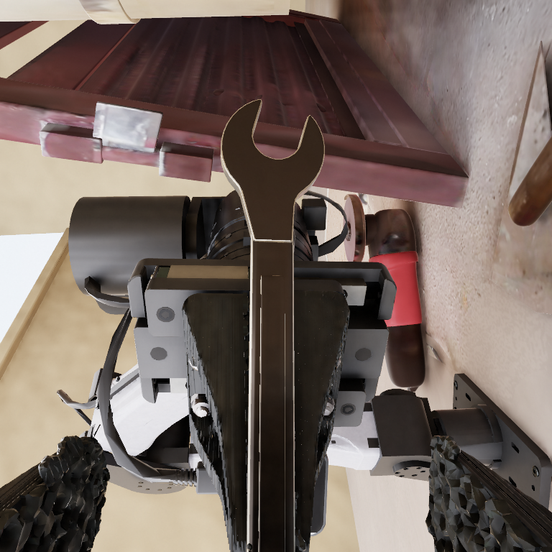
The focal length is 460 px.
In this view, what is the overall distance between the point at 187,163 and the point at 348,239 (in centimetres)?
35.9

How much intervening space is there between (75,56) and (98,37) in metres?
0.140

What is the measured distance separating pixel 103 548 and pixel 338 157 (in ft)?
5.165

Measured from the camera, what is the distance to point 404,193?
578 mm

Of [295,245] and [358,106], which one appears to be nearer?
[295,245]

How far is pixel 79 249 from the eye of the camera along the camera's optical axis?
23.6 cm

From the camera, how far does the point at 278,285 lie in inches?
4.70

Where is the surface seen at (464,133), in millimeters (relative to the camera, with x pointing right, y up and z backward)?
(236, 178, -573)

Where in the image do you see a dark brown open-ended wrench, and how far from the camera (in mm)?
[271, 287], 119 mm

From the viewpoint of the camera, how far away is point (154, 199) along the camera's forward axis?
25.1 cm

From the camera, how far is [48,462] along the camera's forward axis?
0.247 ft

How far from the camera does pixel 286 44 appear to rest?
109.2cm

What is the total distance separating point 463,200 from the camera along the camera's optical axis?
589 mm

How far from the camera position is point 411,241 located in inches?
29.74

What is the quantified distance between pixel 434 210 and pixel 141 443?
20.44 inches

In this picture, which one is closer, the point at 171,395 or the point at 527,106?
the point at 171,395

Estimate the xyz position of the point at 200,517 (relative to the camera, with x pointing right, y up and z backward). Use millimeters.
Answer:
(-261, -838, -1594)

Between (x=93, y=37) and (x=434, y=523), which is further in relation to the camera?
(x=93, y=37)
